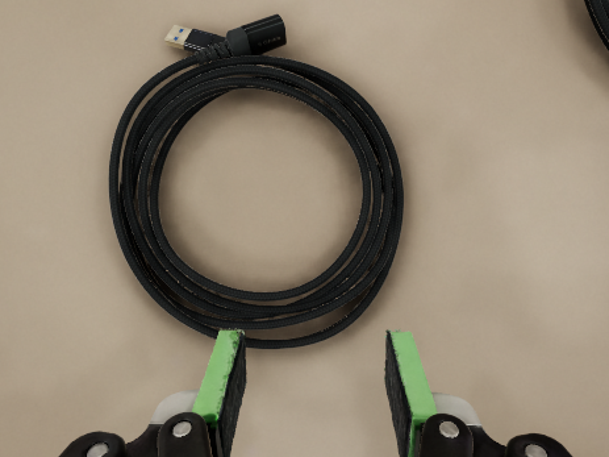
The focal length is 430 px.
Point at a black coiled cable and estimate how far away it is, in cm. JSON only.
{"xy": [257, 40], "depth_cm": 22.3}
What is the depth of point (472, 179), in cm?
23.6
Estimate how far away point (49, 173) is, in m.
0.238
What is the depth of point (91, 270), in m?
0.232
